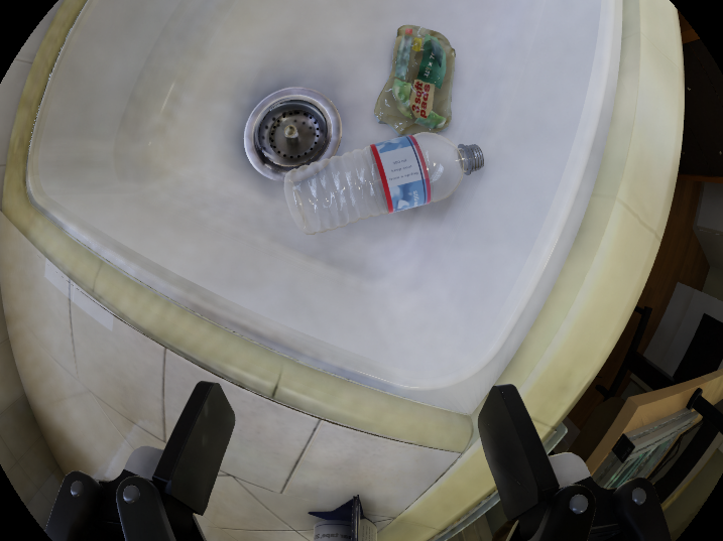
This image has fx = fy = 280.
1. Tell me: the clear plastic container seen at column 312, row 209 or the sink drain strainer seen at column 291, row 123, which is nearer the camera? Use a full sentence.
Comparing the clear plastic container seen at column 312, row 209 and the sink drain strainer seen at column 291, row 123, the smaller distance from the camera belongs to the clear plastic container.
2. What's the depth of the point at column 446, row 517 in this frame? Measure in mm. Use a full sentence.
The camera depth at the point at column 446, row 517 is 180 mm.
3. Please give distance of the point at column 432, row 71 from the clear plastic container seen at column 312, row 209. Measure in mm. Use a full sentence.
The vector from the point at column 432, row 71 to the clear plastic container seen at column 312, row 209 has a length of 194 mm.
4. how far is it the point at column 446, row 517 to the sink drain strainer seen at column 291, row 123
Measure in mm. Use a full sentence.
The real-world distance between the point at column 446, row 517 and the sink drain strainer seen at column 291, row 123 is approximately 441 mm.
